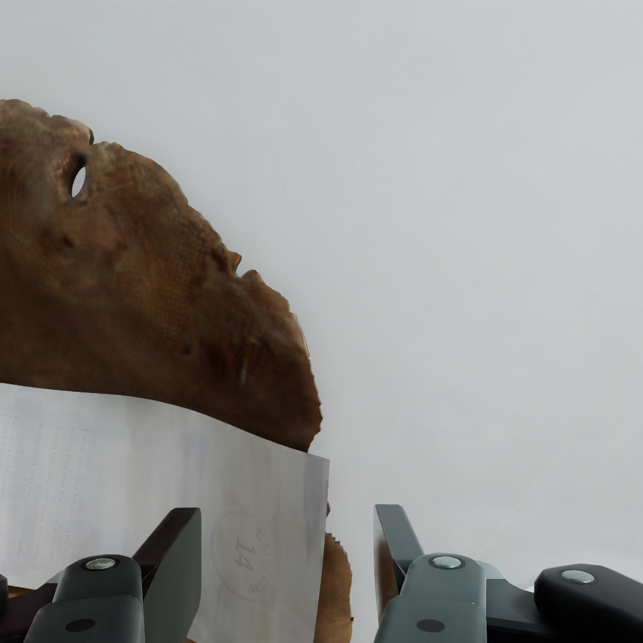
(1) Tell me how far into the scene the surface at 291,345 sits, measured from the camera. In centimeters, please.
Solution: around 19.2 centimeters
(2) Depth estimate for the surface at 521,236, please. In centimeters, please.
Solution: around 24.2 centimeters
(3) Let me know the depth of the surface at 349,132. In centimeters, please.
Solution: around 24.9 centimeters
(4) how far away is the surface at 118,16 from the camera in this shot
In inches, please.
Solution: around 10.2 inches
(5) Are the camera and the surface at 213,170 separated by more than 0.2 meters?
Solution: yes
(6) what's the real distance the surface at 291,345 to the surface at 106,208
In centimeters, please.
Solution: around 7.4 centimeters
